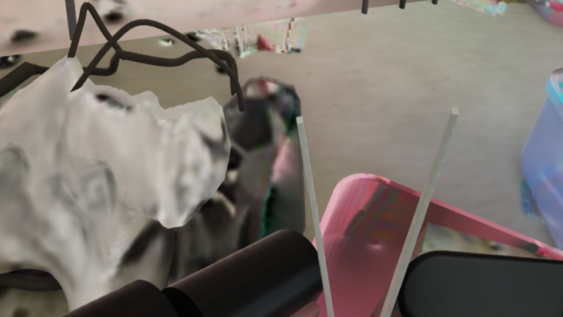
Q1. Depth of the surface at (80, 228) from the viewer?
A1. I'd estimate 29.2 centimetres.

Q2. The arched black wire located at (171, 31) is how far from the camera?
A2. Roughly 31.0 centimetres.

Q3. What is the depth value of the surface at (208, 170)?
A3. It's about 28.6 centimetres away.

Q4. What is the depth value of the thin grey strip located at (400, 276)?
A4. Roughly 8.5 centimetres.

Q5. What's the depth to the surface at (27, 169)?
A5. 29.8 centimetres, roughly.

Q6. Estimate depth: the surface at (386, 316).
A6. 9.7 centimetres or so.

Q7. What's the camera's distance to the surface at (442, 310)?
A7. The surface at (442, 310) sits about 9.3 centimetres away.

Q8. What is the direct line distance between the surface at (27, 169) and the thin grey strip located at (400, 276)?
A8. The distance is about 26.3 centimetres.

